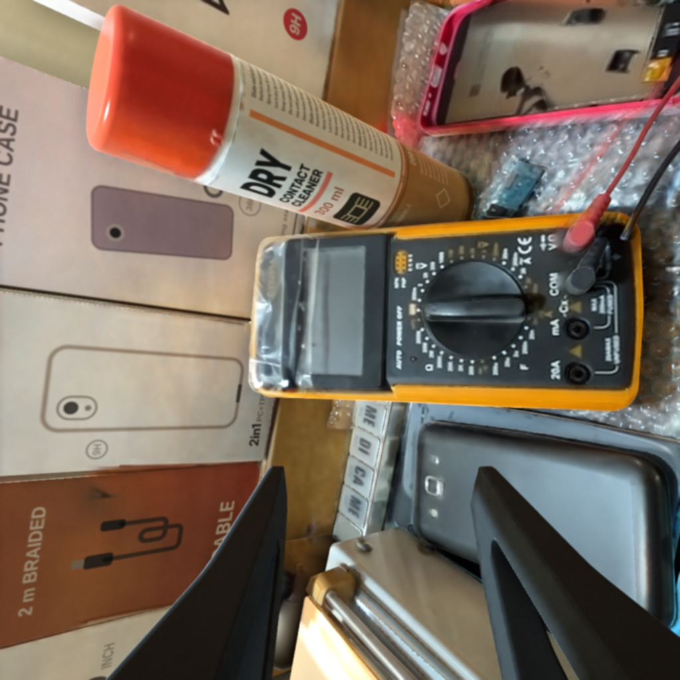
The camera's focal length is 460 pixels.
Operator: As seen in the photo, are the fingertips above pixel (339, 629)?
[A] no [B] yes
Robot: [B] yes
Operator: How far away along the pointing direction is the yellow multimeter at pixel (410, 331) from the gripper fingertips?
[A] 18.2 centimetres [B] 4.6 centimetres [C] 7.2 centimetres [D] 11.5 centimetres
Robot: [D] 11.5 centimetres
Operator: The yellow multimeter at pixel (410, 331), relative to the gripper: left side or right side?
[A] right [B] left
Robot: [A] right
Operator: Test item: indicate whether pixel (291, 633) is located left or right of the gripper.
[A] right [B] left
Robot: [B] left
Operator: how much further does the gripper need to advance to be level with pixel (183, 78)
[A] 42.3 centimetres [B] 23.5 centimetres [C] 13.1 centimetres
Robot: [C] 13.1 centimetres
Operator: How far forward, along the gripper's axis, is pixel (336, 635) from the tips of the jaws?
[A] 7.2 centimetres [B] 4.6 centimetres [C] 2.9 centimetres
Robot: [C] 2.9 centimetres
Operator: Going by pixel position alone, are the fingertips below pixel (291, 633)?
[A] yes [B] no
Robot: [B] no
